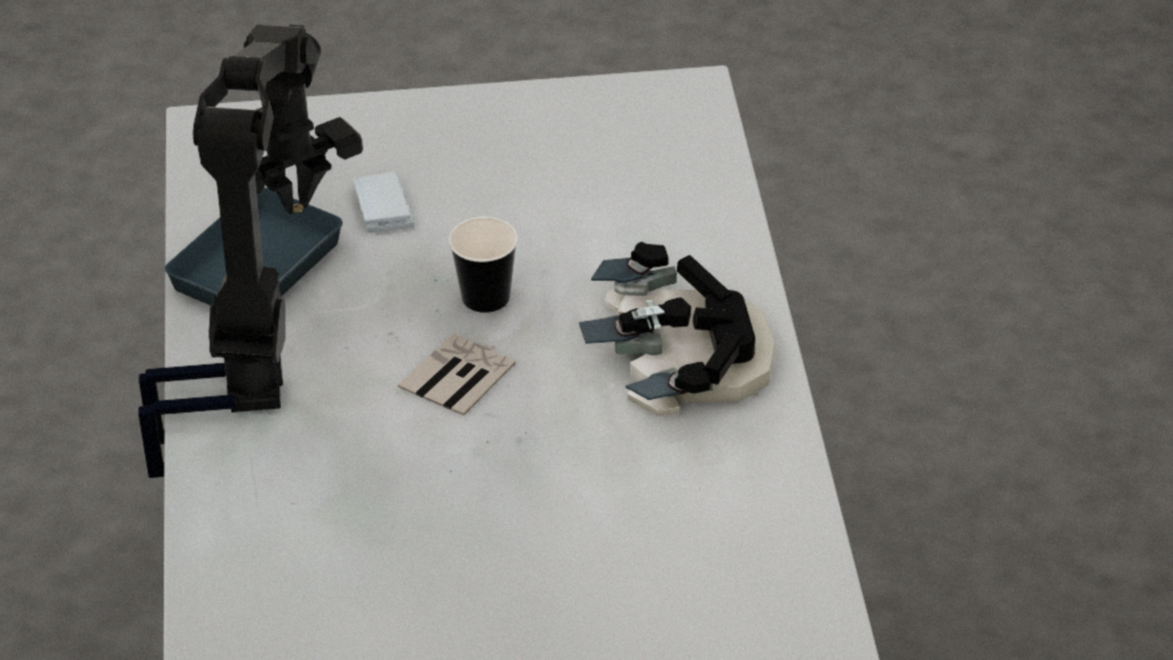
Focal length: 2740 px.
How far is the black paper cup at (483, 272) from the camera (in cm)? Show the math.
Actual span ≈ 12.4 cm
Edges: (483, 216), (483, 312)
Apparent span = 312 - 216 = 96 px
Distance = focal length * actual span / apparent span = 2740 * 12.4 / 96 = 353.9 cm
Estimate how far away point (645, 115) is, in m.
3.853
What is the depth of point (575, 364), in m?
3.462
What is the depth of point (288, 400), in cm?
341.8
